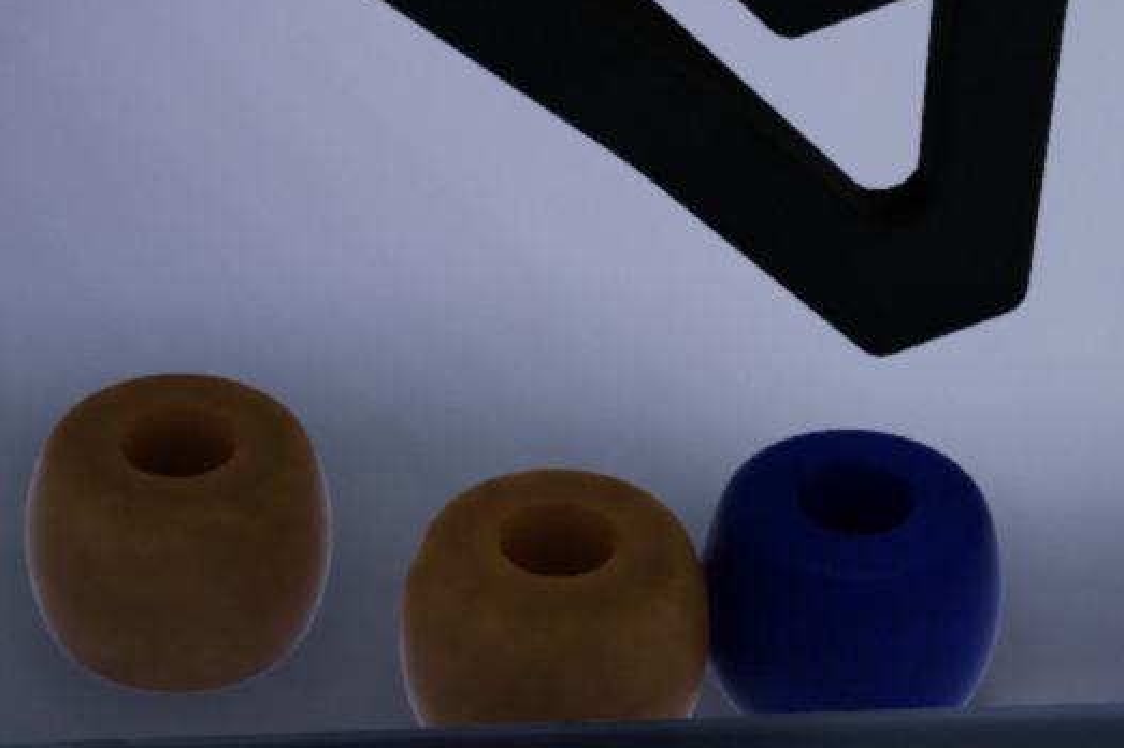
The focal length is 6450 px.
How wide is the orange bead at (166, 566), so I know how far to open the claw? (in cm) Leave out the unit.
2.8

